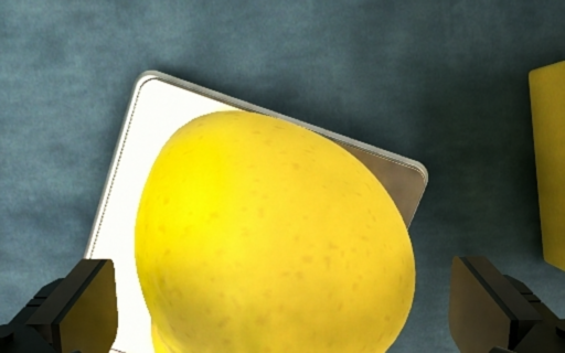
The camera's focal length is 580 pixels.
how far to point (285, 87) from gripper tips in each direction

right: 0.001 metres, then up: 0.046 metres, then forward: 0.064 metres

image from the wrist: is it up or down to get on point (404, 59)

up

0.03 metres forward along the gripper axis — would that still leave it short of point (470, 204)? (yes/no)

yes

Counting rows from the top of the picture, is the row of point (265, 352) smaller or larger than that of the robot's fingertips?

larger

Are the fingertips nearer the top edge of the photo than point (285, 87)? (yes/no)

no

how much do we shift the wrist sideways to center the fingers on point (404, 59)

right: 0.043 metres

